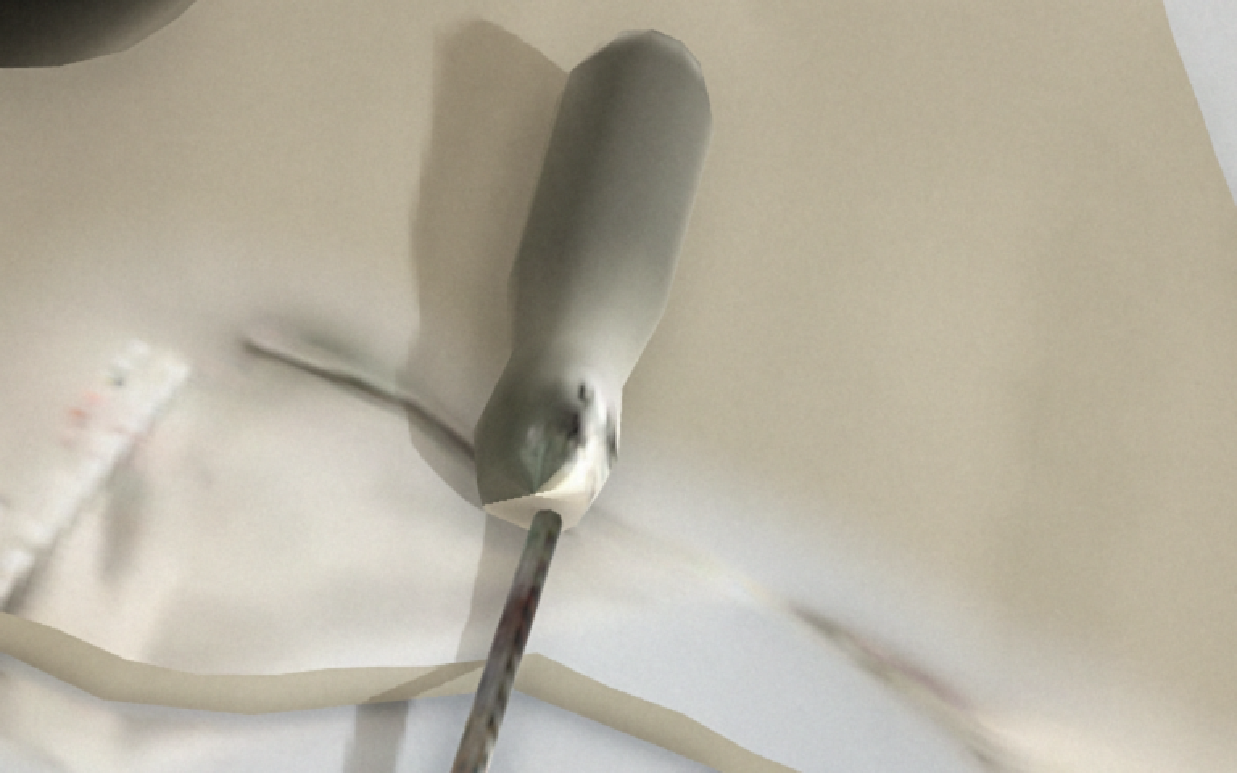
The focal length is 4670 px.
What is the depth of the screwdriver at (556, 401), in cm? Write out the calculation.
Real span ≈ 1.4 cm
Opposite edges: (496, 385), (620, 419)
Span in pixels = √((620 − 496)² + (419 − 385)²) = 129 px
Depth = focal length × real span / span in pixels = 4670 × 1.4 / 129 = 50.7 cm
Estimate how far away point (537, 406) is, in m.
0.498
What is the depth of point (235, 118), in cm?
52.4
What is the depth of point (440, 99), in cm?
54.5
